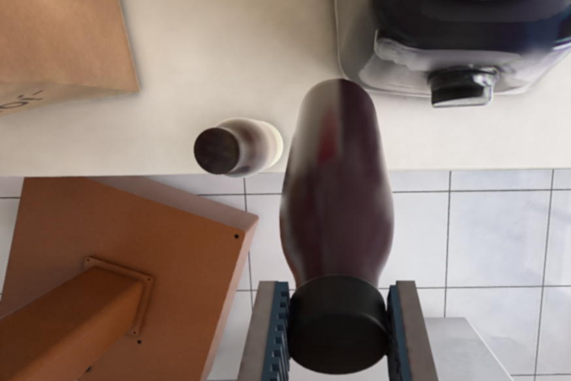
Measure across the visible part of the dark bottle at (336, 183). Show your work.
True size: about 4.5 cm
Opposite edges: (283, 183), (390, 184)
Size in the image = sqrt((390 - 283)^2 + (184 - 183)^2) = 107 px
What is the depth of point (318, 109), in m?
0.212
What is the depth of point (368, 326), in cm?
11.8
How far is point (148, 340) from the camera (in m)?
1.124
